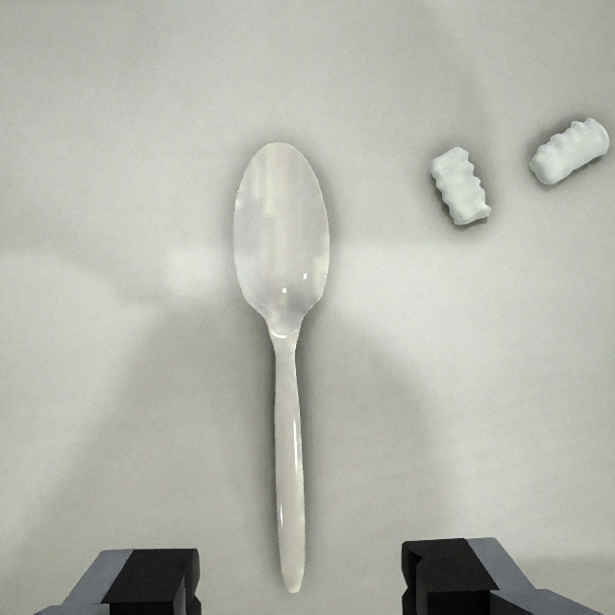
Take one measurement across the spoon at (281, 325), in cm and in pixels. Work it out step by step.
Physical size: about 14.0 cm
Edge pixels: (281, 142), (281, 567)
Size in the image = 567 - 142 = 425 px
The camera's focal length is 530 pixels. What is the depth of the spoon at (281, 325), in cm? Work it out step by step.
Depth = focal length * physical size / size in the image = 530 * 14.0 / 425 = 17.5 cm
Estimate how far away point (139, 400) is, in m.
0.177
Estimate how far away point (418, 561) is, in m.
0.078
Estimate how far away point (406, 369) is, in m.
0.178
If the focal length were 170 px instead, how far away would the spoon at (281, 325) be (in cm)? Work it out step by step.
Depth = focal length * physical size / size in the image = 170 * 14.0 / 425 = 5.6 cm
